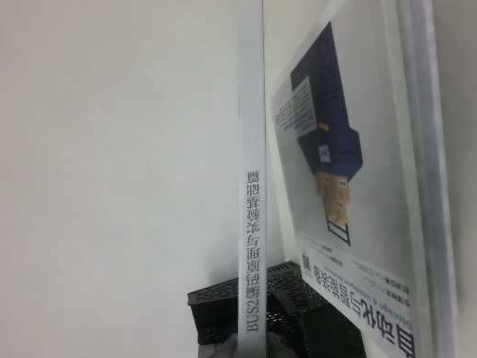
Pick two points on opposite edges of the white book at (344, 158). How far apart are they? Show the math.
Actual size ~ 28.4 cm
Endpoints: (326, 4), (365, 334)
Size in the image = sqrt((365 - 326)**2 + (334 - 4)**2) = 332 px
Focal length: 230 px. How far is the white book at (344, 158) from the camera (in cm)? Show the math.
Depth = focal length * actual size / size in the image = 230 * 28.4 / 332 = 19.7 cm
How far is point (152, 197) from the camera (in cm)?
50.8
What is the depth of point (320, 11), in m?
0.269
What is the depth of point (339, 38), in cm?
16.7
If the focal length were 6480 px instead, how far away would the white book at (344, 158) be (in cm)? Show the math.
Depth = focal length * actual size / size in the image = 6480 * 28.4 / 332 = 554.3 cm
